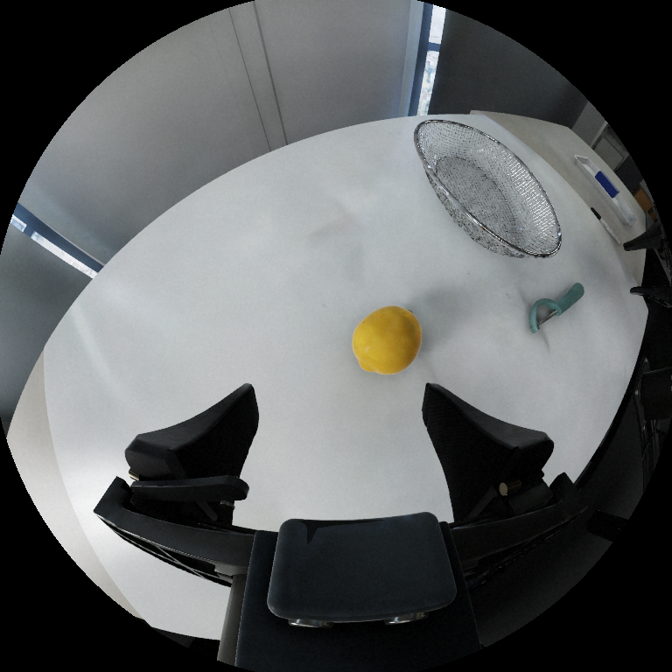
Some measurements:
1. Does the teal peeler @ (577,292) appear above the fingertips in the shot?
yes
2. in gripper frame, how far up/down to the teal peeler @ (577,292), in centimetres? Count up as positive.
5.9
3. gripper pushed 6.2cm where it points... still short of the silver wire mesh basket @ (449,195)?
yes
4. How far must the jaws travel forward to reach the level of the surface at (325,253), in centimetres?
18.7
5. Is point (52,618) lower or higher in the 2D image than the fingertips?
lower
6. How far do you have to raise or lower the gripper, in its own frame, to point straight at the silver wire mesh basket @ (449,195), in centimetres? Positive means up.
14.5
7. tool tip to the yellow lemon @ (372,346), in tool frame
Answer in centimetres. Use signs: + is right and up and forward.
(2.5, 0.2, 6.9)
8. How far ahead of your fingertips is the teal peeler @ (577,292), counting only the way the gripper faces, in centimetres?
12.7
